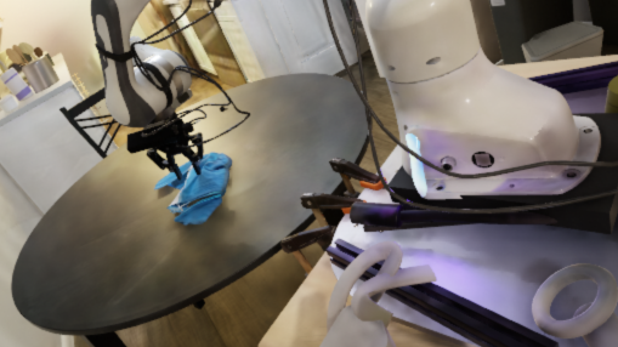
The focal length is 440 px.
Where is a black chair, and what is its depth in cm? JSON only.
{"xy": [79, 108], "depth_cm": 215.6}
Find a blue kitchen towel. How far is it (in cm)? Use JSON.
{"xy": [210, 164], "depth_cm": 111.9}
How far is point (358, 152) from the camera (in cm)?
95.5
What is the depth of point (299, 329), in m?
0.54
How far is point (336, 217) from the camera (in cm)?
99.1
